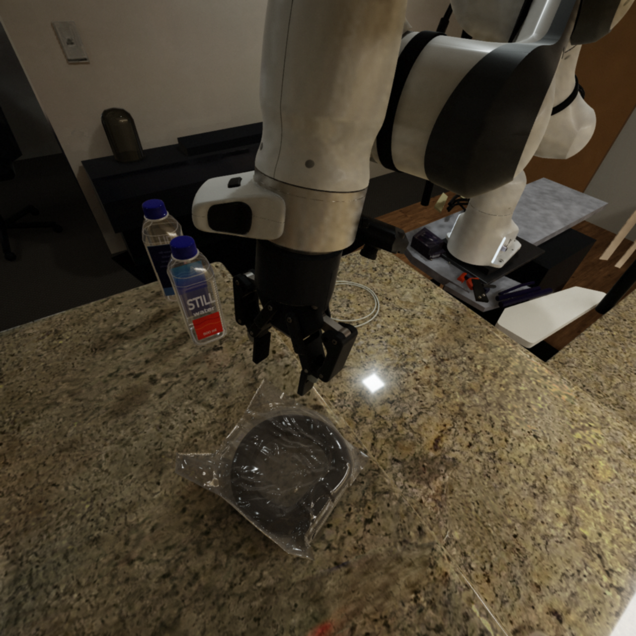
For the point at <568, 374> versus the dark rounded cylinder at <123, 147>, the deeper object is the dark rounded cylinder at <123, 147>.
The difference in camera distance, the point at <91, 172> minus the beige slats at <607, 254>, is ninety-eight centimetres.
The dark package at <308, 464> and the beige slats at <607, 254> sit about eighty-four centimetres from each other.
The picture puts the dark package at <308, 464> at a depth of forty centimetres.
